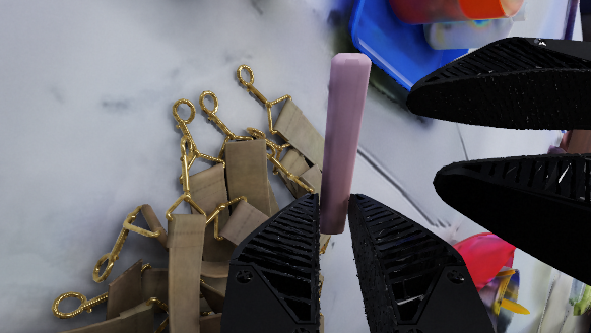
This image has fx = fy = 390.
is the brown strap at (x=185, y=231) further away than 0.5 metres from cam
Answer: No
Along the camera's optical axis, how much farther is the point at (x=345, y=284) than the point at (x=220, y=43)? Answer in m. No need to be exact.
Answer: 0.20 metres more distance.
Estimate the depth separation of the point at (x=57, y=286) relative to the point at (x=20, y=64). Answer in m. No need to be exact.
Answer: Estimated 0.03 metres.
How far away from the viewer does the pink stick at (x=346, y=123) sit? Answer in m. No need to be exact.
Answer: Estimated at 0.13 metres.
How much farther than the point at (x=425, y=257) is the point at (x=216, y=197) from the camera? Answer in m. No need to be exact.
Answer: Roughly 0.21 metres.
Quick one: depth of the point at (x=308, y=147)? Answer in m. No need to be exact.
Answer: Looks like 0.39 metres.
